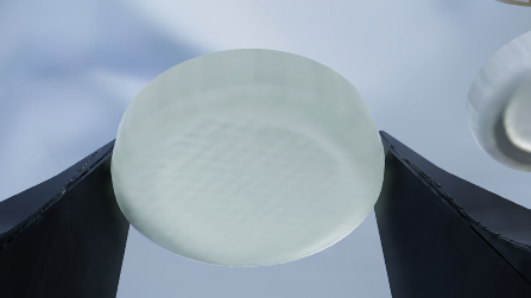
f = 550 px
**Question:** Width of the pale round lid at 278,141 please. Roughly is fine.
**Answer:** Approximately 0.06m

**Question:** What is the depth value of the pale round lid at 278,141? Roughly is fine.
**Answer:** Approximately 0.12m

